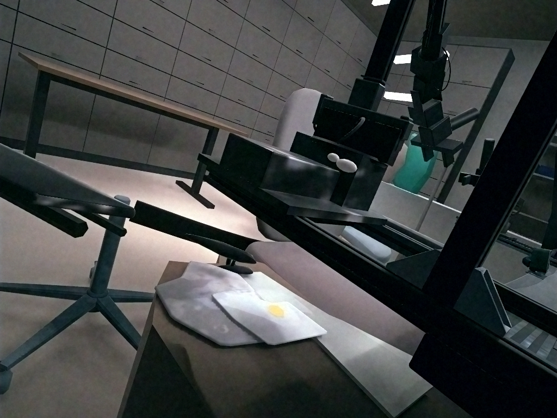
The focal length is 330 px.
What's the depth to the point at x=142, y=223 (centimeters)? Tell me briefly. The depth is 101.7 centimetres.
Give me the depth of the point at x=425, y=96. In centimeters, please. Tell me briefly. Around 56.4 centimetres.
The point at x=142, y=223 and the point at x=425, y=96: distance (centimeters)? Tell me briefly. That's roughly 84.6 centimetres.
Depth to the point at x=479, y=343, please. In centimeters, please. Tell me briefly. It's about 18.3 centimetres away.
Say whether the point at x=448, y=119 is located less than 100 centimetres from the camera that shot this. Yes.
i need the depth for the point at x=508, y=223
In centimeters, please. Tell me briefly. Around 114.8 centimetres.
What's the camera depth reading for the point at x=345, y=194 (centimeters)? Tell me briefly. Close to 36.9 centimetres.
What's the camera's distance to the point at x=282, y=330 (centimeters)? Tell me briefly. 39.6 centimetres from the camera.
